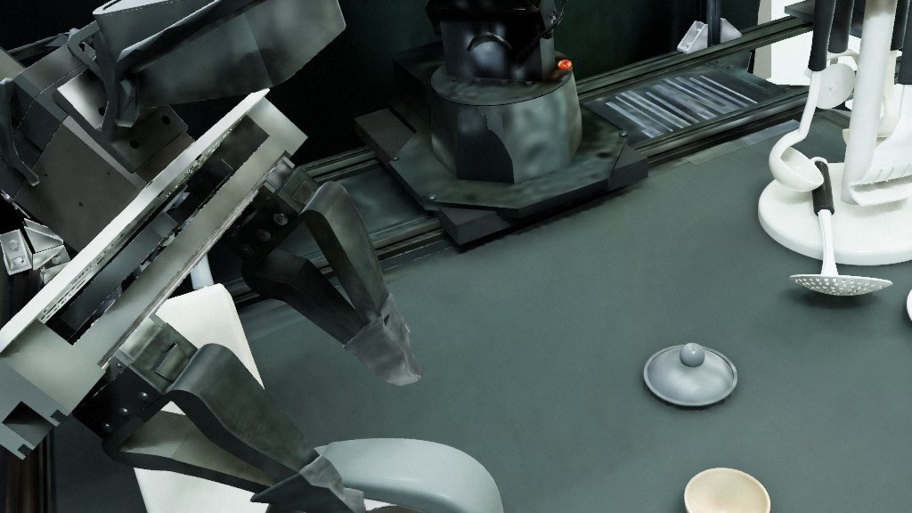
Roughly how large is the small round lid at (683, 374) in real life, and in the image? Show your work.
Real size ≈ 5.8 cm
Opposite edges: (643, 374), (737, 374)
Size in the image = 737 - 643 = 94 px
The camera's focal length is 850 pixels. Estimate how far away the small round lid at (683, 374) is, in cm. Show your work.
Depth = focal length * real size / size in the image = 850 * 5.8 / 94 = 52.4 cm
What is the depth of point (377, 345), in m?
0.32
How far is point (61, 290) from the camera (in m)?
0.22
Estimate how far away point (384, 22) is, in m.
0.90
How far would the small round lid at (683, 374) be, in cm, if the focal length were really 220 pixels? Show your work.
Depth = focal length * real size / size in the image = 220 * 5.8 / 94 = 13.6 cm
